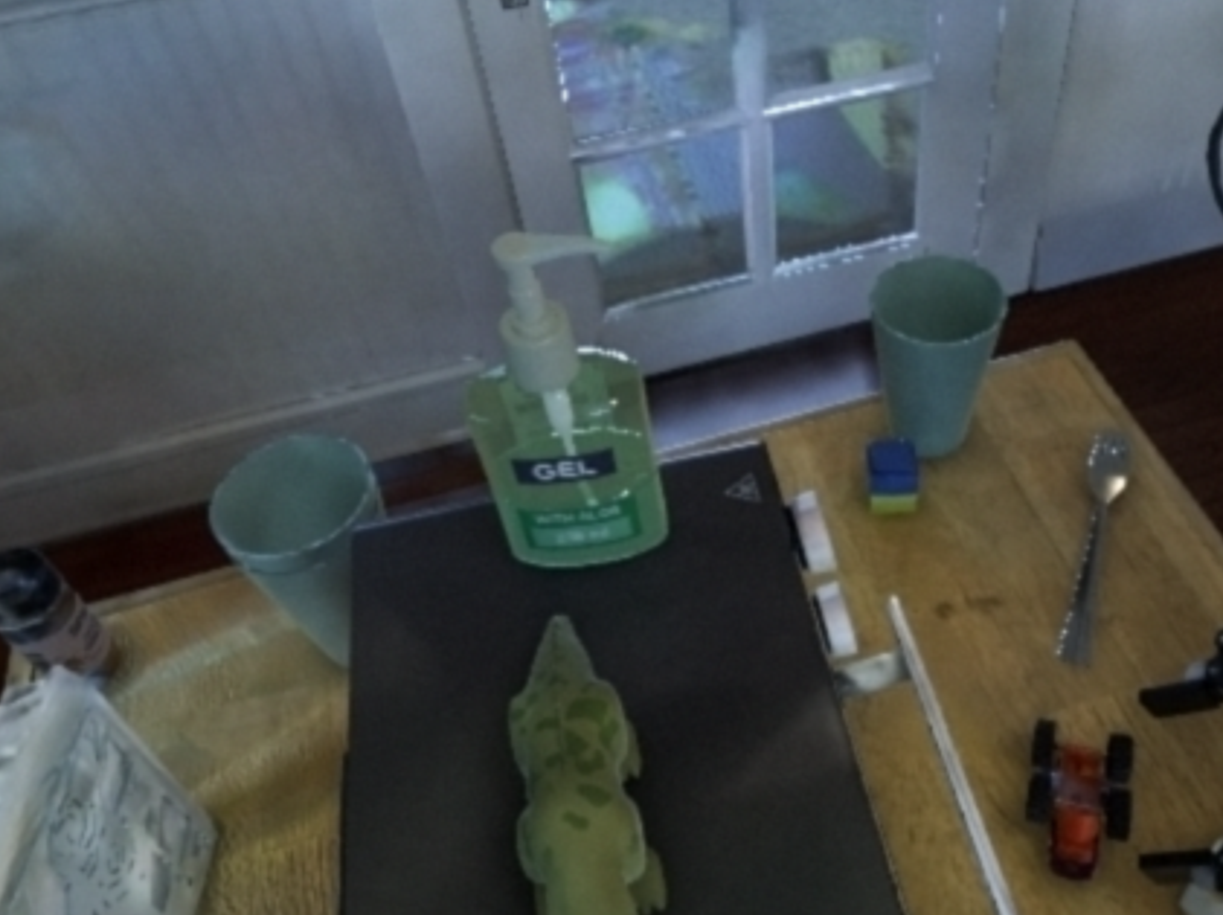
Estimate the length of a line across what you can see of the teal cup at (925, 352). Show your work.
Physical size ≈ 7.8 cm
Edge pixels: (874, 335), (984, 371)
Apparent size = √((984 - 874)² + (371 - 335)²) = 116 px
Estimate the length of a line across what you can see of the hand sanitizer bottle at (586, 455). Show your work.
Physical size ≈ 6.9 cm
Edge pixels: (487, 473), (653, 444)
Apparent size = √((653 - 487)² + (473 - 444)²) = 169 px
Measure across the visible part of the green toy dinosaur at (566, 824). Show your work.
Physical size ≈ 4.3 cm
Edge pixels: (517, 834), (638, 811)
Apparent size = √((638 - 517)² + (834 - 811)²) = 123 px
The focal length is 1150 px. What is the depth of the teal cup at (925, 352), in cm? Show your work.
Depth = focal length · physical size / apparent size = 1150 · 7.8 / 116 = 77.3 cm
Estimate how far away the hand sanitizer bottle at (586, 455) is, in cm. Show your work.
Depth = focal length · physical size / apparent size = 1150 · 6.9 / 169 = 47.0 cm
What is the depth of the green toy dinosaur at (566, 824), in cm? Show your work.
Depth = focal length · physical size / apparent size = 1150 · 4.3 / 123 = 40.2 cm
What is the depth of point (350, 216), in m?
1.733
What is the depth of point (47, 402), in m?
1.802
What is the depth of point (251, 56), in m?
1.522
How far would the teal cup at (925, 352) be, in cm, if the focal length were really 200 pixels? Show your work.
Depth = focal length · physical size / apparent size = 200 · 7.8 / 116 = 13.4 cm
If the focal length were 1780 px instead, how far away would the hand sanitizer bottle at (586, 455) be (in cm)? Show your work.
Depth = focal length · physical size / apparent size = 1780 · 6.9 / 169 = 72.7 cm
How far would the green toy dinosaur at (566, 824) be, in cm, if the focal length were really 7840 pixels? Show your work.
Depth = focal length · physical size / apparent size = 7840 · 4.3 / 123 = 274.1 cm
